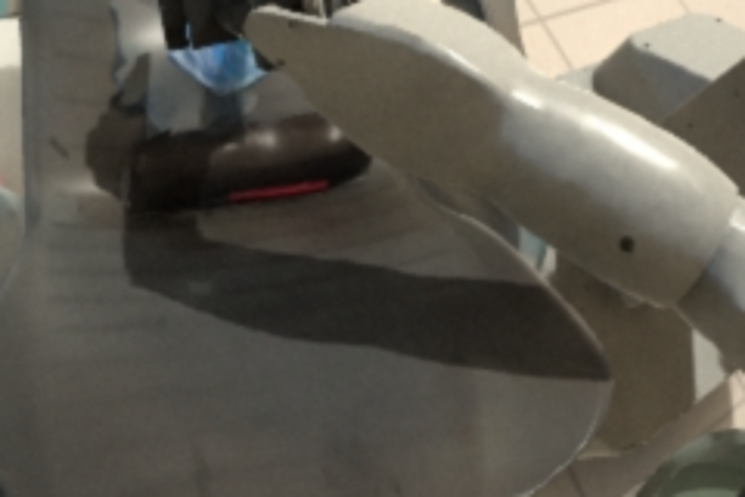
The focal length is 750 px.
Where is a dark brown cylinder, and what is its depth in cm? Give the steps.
Location: (175, 184)
Opposite edges: (244, 124), (252, 201)
Span in pixels = sqrt((252 - 244)**2 + (201 - 124)**2) = 77 px
True span ~ 7.5 cm
Depth = focal length * true span / span in pixels = 750 * 7.5 / 77 = 73.1 cm
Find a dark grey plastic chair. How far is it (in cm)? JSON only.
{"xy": [271, 420], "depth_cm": 45.2}
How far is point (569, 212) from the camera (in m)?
0.435
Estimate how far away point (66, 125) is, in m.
0.677
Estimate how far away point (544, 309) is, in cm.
54.2
